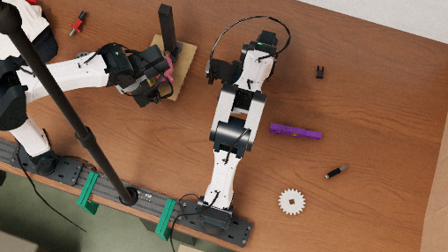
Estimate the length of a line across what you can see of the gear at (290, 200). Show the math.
True size ≈ 7.0 cm
Endpoints: (286, 190), (297, 213)
Size in the image = √((297 − 286)² + (213 − 190)²) = 25 px
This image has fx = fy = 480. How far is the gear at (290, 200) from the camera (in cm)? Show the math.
Distance = focal length × true size / size in the image = 480 × 7.0 / 25 = 134.4 cm
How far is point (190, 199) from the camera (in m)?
1.341
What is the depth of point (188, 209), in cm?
130.4
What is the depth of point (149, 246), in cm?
204.2
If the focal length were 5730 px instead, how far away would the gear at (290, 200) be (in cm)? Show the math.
Distance = focal length × true size / size in the image = 5730 × 7.0 / 25 = 1604.4 cm
